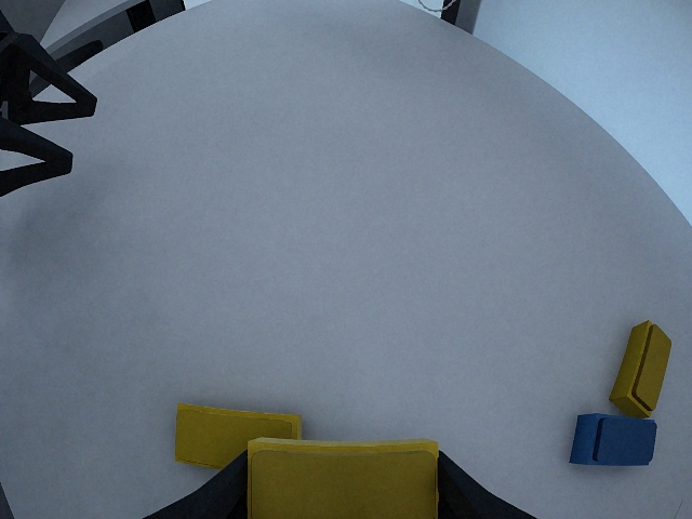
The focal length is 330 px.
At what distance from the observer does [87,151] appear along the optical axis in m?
0.252

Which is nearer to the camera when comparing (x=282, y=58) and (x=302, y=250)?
(x=302, y=250)

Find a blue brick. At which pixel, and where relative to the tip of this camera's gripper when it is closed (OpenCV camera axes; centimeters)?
(589, 435), offset (14.4, 2.9, 3.3)

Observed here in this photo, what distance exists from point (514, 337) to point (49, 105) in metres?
0.344

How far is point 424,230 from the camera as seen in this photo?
21.0 cm

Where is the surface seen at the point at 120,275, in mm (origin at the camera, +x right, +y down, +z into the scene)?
(-159, 11, 192)

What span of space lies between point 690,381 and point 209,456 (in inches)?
14.31

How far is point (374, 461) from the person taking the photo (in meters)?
0.087

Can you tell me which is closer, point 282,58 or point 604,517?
point 604,517

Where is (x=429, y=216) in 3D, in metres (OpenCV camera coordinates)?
(0.057, -0.029, 0.215)

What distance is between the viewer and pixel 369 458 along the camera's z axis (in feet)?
0.288

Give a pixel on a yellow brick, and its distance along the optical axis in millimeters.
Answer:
(646, 337), 155 millimeters

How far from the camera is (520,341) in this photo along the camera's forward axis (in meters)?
0.176

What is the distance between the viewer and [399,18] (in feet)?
1.220

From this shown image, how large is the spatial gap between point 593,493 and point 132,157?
0.446 m

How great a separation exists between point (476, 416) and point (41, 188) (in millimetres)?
435

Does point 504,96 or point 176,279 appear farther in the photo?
point 504,96

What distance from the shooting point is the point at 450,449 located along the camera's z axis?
15.0 cm

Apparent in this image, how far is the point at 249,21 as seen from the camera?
371 mm
